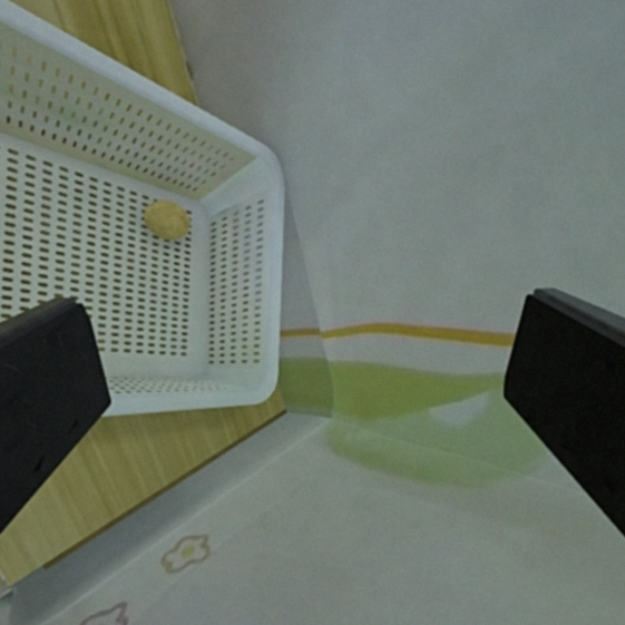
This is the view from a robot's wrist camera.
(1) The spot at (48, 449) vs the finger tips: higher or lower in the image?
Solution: Lower.
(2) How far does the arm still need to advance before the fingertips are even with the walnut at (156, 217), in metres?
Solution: 0.32 metres.
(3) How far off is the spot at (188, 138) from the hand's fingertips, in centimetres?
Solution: 35 centimetres.
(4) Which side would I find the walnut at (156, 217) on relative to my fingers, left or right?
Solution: Left.
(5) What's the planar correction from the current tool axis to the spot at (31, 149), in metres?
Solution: 0.24 metres to the left, 0.05 metres up.
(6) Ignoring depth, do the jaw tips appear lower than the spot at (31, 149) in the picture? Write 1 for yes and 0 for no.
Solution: 1.
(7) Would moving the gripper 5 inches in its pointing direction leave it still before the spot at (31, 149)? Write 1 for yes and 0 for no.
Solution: 1
